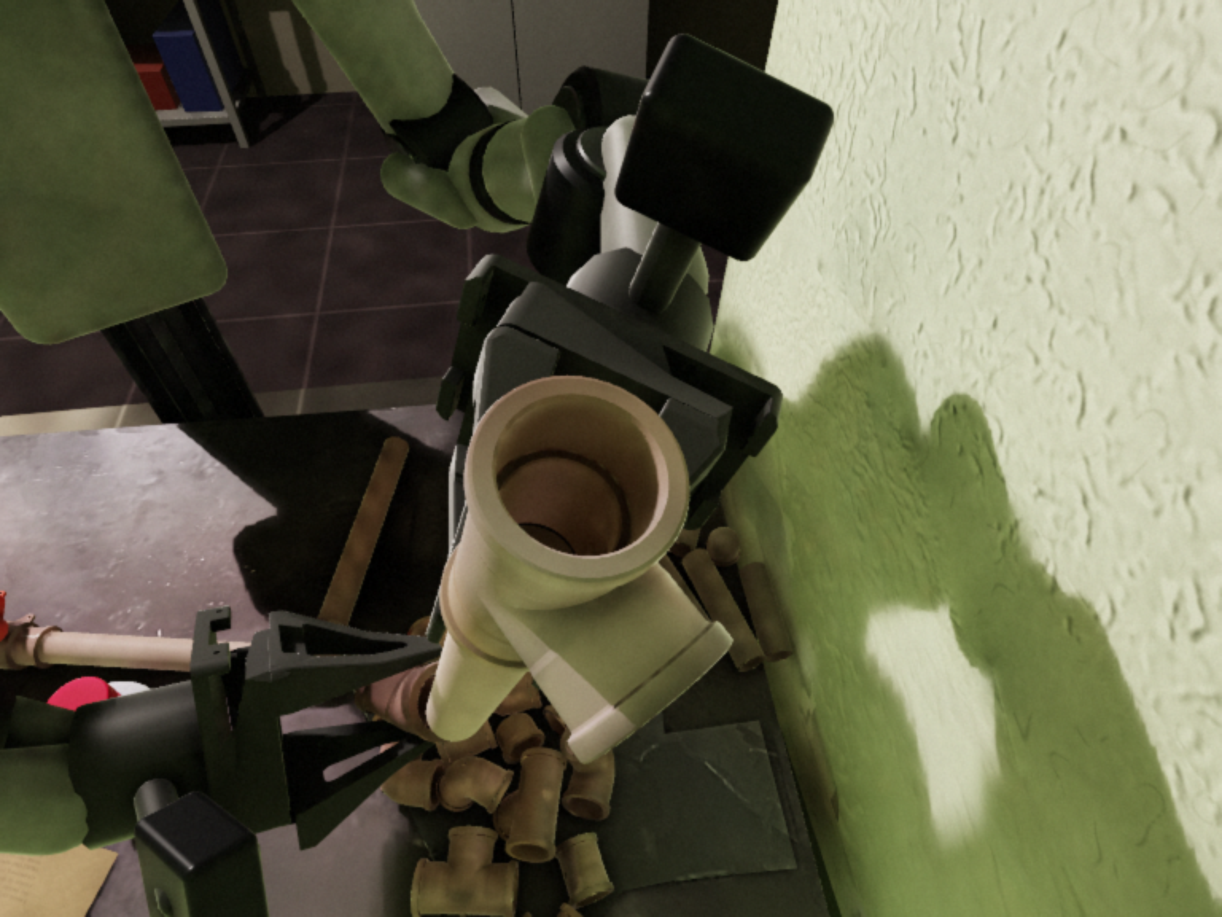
Report the depth value at the tee pipe fitting located at x=607, y=623. (in m) Use a full sentence.
From the lens, the tee pipe fitting located at x=607, y=623 is about 0.123 metres away.

What would you say the width of the tee pipe fitting located at x=607, y=623 is? (in m) Use a full sentence.
Measured across, the tee pipe fitting located at x=607, y=623 comes to 0.053 metres.

